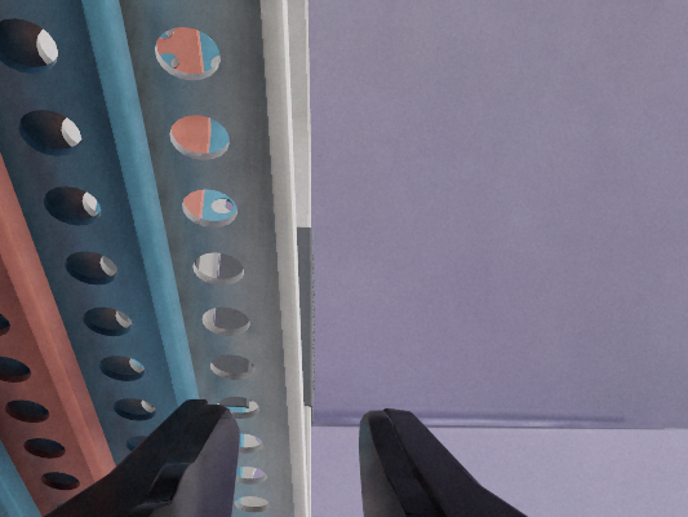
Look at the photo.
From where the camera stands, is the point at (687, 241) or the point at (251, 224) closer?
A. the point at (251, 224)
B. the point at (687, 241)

A. the point at (251, 224)

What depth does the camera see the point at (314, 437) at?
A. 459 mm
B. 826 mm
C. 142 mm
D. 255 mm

B. 826 mm

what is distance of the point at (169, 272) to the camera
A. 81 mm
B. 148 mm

B. 148 mm

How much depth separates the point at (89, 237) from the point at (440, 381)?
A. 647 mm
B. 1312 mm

A. 647 mm

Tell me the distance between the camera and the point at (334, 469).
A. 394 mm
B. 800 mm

B. 800 mm

